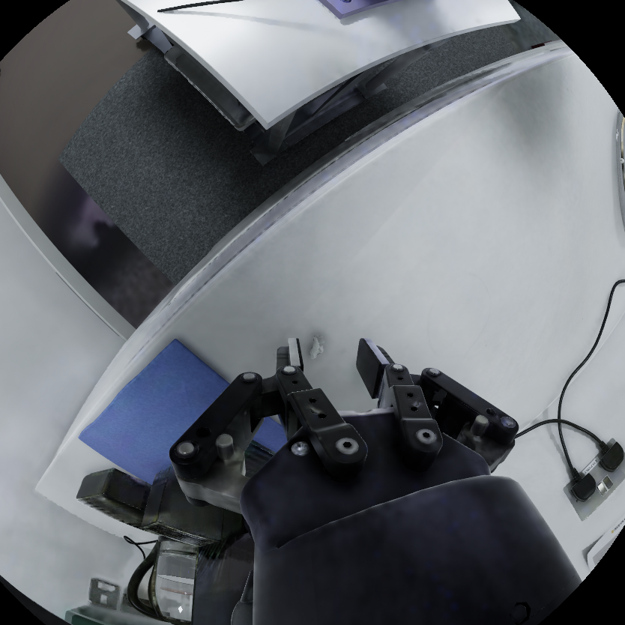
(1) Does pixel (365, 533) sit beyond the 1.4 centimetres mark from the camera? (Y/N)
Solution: Y
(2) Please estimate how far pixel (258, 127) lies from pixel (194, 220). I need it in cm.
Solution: 44.3
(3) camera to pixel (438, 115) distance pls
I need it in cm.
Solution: 15.2
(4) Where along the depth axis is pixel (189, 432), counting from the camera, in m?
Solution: 0.077
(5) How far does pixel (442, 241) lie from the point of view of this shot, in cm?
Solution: 19.8
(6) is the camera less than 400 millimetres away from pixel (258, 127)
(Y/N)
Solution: N
